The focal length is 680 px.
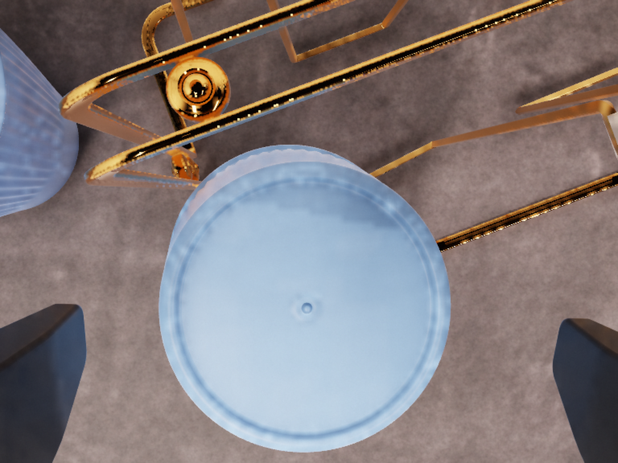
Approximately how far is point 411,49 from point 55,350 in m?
0.071

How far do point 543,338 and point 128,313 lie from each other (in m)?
0.175

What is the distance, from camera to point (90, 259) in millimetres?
284

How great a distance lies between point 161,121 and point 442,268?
0.591ft

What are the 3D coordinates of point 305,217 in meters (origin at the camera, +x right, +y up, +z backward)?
(-0.001, 0.003, -0.135)

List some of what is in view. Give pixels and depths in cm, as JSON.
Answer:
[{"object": "gold cup rack", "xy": [204, 89], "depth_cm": 10.8}, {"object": "blue cup", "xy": [309, 252], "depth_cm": 13.6}]

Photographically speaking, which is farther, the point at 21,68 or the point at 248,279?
the point at 21,68

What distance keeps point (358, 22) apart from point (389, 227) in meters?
0.174

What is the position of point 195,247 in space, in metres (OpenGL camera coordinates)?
(-0.022, -0.003, -0.134)

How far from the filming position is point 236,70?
285 millimetres

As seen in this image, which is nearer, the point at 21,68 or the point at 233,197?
the point at 233,197

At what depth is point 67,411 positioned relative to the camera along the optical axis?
0.102 meters

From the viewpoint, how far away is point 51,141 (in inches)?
9.24

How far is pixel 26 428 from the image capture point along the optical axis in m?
0.089

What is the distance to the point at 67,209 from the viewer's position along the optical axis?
0.284m

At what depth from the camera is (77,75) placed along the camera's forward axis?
28.3 cm

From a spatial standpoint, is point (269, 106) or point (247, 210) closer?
point (269, 106)

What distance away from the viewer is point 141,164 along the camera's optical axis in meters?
0.285
